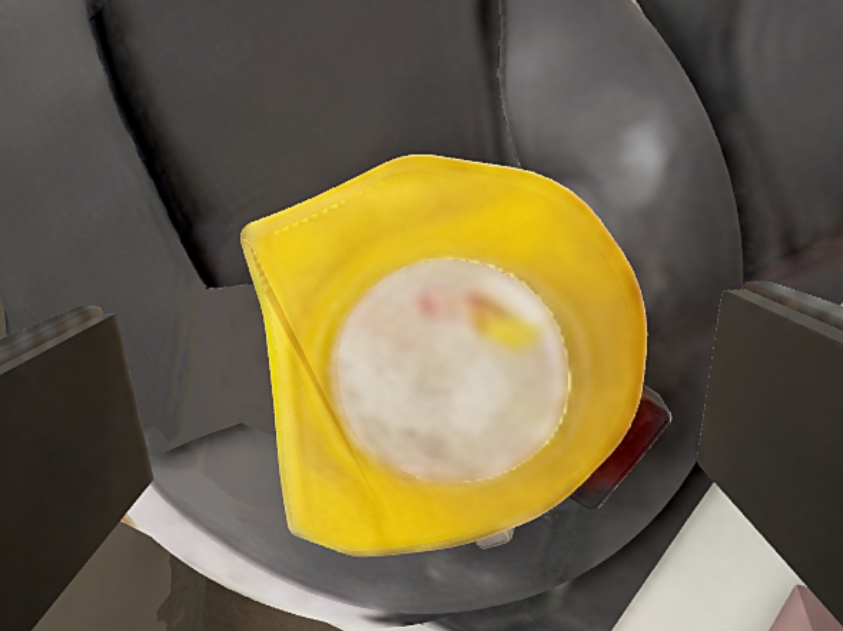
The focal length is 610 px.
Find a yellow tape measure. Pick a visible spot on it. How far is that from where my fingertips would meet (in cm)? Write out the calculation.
Where the fingertips would meet: pixel (421, 389), depth: about 9.4 cm
Yellow tape measure: pixel (493, 407), depth: about 12.6 cm
Forward = object depth - fingertip depth = 12.6 - 9.4 = 3.2 cm
Right of the fingertips: about 1.5 cm
Down from the fingertips: about 0.3 cm
Distance = sqrt(forward^2 + right^2 + down^2) = sqrt(3.2^2 + 1.5^2 + 0.3^2) = 3.5 cm
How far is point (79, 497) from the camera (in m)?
0.079
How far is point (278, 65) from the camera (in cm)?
15.6
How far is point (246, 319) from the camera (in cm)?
18.4
